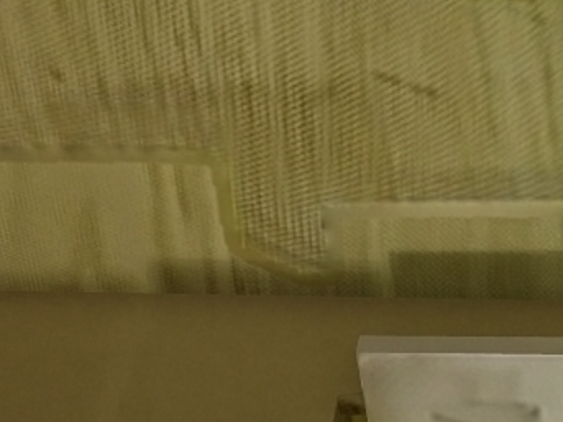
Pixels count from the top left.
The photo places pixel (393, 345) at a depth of 404 mm.
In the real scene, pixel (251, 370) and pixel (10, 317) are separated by 85 mm, point to point.
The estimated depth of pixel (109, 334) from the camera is 457 mm.
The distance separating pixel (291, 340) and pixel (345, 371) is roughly 22 mm.
